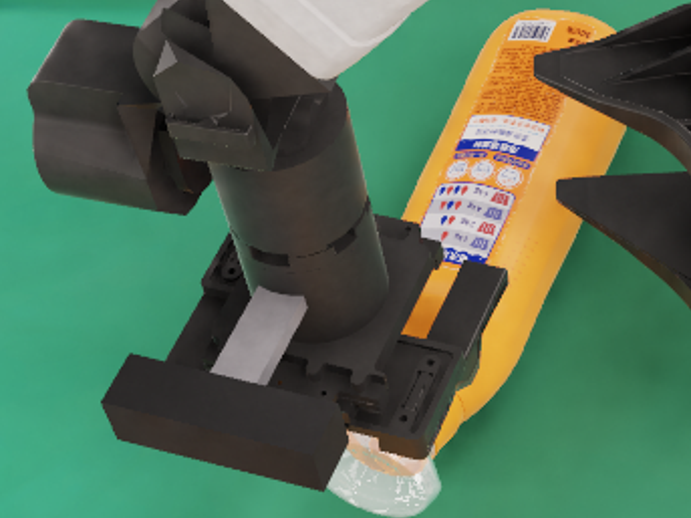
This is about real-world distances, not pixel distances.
Measure point x=313, y=273 to point x=687, y=297, straight line.
=> Approx. 16.7 centimeters.
Depth-wise, point x=613, y=57 or point x=3, y=281: which comes first?
=> Point x=613, y=57.
Estimate depth: point x=540, y=178.
=> Approx. 98.4 centimeters.
Is point x=47, y=142 less than 160 centimeters away from where the picture was taken?
=> Yes.
Distance of point x=313, y=273 from camera < 40 centimeters?
=> No.
Estimate the camera's range to point x=687, y=297.
=> Approx. 83.2 centimeters.
the depth at point x=220, y=438?
=> Approx. 75.5 centimeters.
